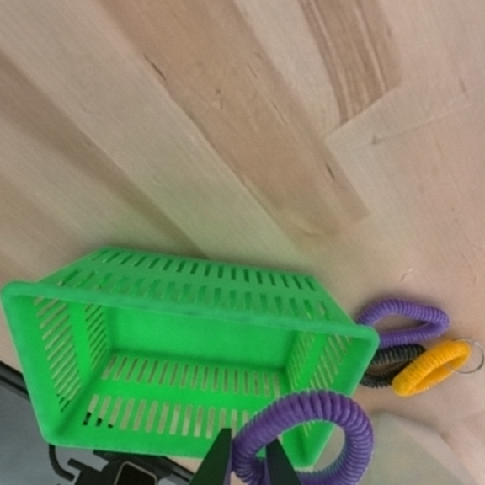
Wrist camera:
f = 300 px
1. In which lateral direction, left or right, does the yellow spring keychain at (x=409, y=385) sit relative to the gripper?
Right for the yellow spring keychain at (x=409, y=385).
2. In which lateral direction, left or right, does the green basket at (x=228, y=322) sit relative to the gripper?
Left for the green basket at (x=228, y=322).
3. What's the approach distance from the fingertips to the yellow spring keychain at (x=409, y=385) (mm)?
Roughly 70 millimeters.
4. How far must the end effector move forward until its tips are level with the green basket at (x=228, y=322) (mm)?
The green basket at (x=228, y=322) is 89 millimeters ahead.
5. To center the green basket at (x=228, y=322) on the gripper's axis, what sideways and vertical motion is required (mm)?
It's 14 millimeters left and 11 millimeters down.
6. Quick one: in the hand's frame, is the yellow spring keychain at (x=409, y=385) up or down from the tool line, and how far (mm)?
Move 44 millimeters down.
